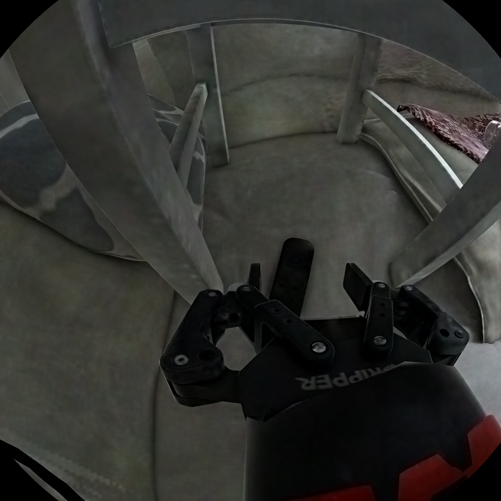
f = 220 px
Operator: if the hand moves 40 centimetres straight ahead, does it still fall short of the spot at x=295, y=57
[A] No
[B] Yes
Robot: [A] No
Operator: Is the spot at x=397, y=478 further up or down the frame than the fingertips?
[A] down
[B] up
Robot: [A] down
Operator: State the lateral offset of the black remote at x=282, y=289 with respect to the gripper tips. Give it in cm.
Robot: left by 1.1 centimetres
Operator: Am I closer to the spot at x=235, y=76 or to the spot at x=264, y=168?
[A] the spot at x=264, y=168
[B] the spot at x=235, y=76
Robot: [A] the spot at x=264, y=168
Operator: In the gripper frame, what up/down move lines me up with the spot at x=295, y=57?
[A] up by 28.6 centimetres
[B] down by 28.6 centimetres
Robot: [A] up by 28.6 centimetres
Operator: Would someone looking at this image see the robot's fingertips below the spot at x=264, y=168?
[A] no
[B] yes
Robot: [B] yes
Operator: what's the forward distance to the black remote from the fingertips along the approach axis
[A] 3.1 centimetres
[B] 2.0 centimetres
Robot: [A] 3.1 centimetres
